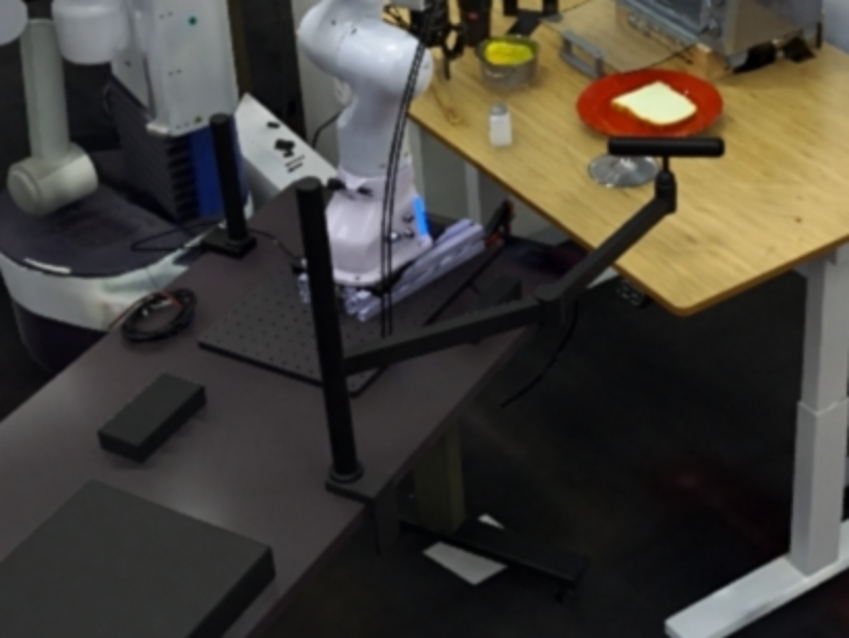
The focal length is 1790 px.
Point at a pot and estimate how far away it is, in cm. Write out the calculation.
Pixel: (524, 75)
Endpoints: (478, 61), (538, 61)
Size in the image = 538 − 478 = 60 px
Real size ≈ 11.0 cm
Distance = focal length × real size ÷ size in the image = 1790 × 11.0 ÷ 60 = 328.2 cm
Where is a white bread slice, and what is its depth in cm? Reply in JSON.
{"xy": [669, 112], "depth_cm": 313.2}
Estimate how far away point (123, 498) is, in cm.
244.1
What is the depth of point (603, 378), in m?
3.909
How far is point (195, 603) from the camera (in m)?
2.267
